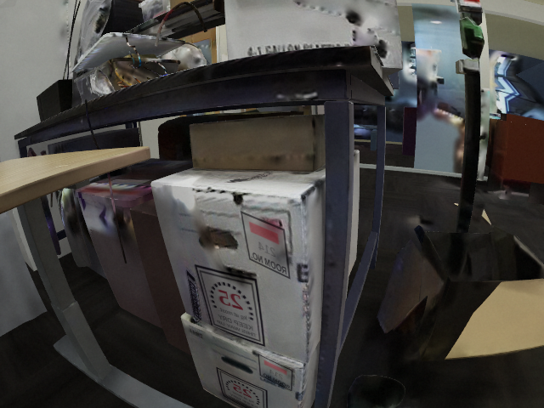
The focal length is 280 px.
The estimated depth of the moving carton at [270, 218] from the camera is 16 in.
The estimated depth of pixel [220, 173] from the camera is 21 in.
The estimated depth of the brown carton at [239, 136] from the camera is 20 in.
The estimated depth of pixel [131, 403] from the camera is 24 in.
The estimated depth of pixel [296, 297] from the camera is 17 in.
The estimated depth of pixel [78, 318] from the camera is 24 in.
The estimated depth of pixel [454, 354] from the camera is 16 in.
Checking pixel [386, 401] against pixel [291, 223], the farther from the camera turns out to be pixel [386, 401].
